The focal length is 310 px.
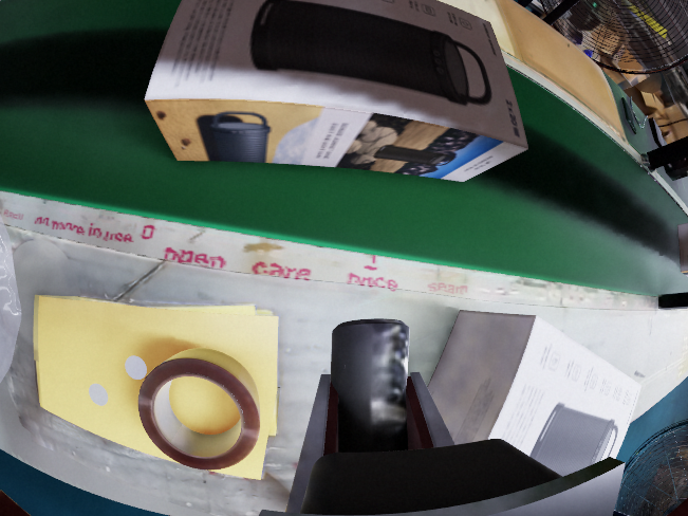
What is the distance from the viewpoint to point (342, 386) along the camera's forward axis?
94 millimetres

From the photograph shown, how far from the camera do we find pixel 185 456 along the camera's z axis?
8.28 inches

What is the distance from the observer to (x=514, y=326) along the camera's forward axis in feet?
0.840

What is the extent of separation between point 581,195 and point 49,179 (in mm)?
860

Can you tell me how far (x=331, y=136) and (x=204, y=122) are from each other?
0.112m

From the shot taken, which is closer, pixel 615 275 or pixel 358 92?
pixel 358 92

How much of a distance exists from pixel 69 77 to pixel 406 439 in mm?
524

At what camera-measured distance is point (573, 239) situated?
17.93 inches

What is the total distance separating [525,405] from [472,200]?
0.888ft

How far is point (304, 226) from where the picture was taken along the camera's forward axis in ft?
1.074

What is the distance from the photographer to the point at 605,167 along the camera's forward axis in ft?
1.738

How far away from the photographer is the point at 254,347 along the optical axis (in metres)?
0.286

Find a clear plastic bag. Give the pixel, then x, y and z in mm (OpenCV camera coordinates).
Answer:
[4, 302], at (-386, 59, 198)

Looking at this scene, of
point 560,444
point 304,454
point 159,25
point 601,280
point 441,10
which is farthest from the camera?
point 601,280

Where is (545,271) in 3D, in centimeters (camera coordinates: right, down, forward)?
(32.2, 2.5, 42.4)

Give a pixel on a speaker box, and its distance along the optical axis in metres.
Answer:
(353, 60), 0.221 metres

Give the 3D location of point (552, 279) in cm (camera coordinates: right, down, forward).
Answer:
(33.9, 3.9, 42.7)

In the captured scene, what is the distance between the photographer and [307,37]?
8.36 inches

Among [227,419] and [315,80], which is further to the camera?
[227,419]
